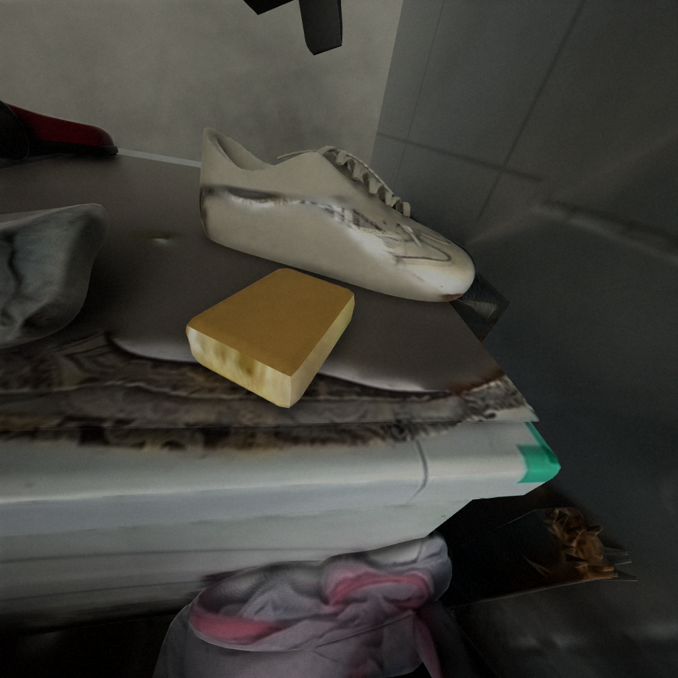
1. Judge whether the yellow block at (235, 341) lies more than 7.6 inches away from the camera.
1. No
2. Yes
1
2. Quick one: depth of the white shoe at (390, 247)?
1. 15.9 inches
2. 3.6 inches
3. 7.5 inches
3
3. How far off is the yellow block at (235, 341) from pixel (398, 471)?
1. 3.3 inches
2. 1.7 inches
1
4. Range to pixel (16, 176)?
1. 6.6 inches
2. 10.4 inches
2
